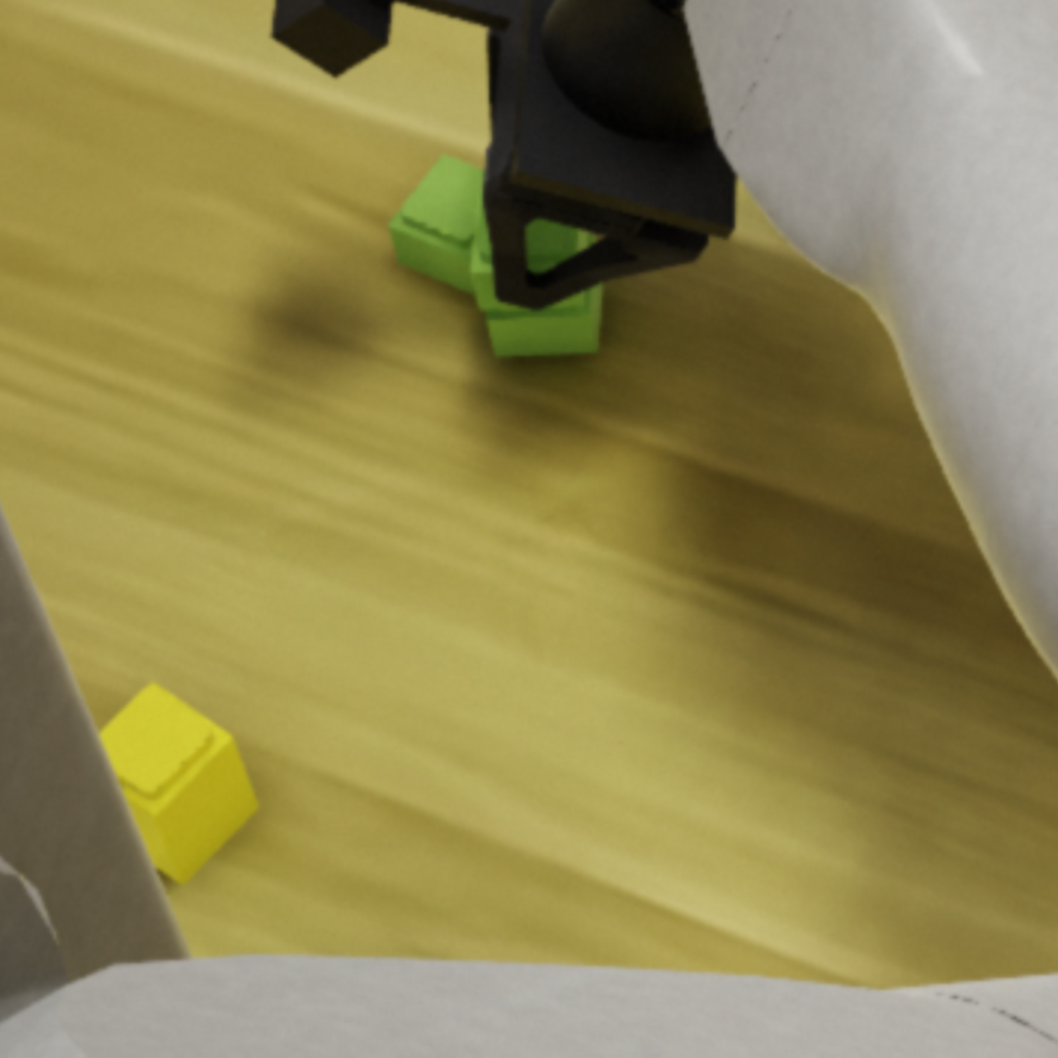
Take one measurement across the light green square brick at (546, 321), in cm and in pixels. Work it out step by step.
Real span ~ 3.4 cm
Opposite edges: (489, 326), (601, 318)
Span in the image = sqrt((601 - 489)**2 + (326 - 318)**2) = 112 px
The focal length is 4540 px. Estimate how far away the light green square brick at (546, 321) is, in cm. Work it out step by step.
Depth = focal length * real span / span in the image = 4540 * 3.4 / 112 = 137.8 cm
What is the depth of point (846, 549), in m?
1.344
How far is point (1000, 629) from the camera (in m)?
1.324
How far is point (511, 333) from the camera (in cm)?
138.5
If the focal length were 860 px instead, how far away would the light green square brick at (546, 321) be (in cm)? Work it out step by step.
Depth = focal length * real span / span in the image = 860 * 3.4 / 112 = 26.1 cm
